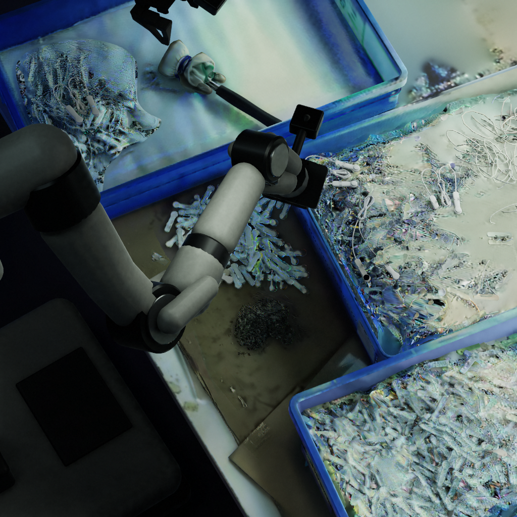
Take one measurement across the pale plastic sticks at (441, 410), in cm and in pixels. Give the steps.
True span ≈ 6.2 cm
Endpoints: (420, 410), (462, 411)
Apparent span = √((462 − 420)² + (411 − 410)²) = 42 px
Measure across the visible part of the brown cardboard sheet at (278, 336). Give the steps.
True span ≈ 21.2 cm
Endpoints: (219, 286), (319, 371)
Apparent span = √((319 − 219)² + (371 − 286)²) = 131 px
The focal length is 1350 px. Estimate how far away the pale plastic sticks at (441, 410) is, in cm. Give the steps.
Depth = focal length × true span / apparent span = 1350 × 6.2 / 42 = 199.3 cm
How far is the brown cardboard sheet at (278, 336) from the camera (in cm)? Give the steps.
Depth = focal length × true span / apparent span = 1350 × 21.2 / 131 = 218.5 cm
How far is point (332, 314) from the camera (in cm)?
211.5
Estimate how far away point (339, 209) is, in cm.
214.6
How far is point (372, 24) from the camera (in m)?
2.26
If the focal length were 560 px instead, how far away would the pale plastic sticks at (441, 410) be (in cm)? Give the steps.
Depth = focal length × true span / apparent span = 560 × 6.2 / 42 = 82.7 cm
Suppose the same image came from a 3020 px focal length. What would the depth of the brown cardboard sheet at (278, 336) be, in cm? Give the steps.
Depth = focal length × true span / apparent span = 3020 × 21.2 / 131 = 488.7 cm
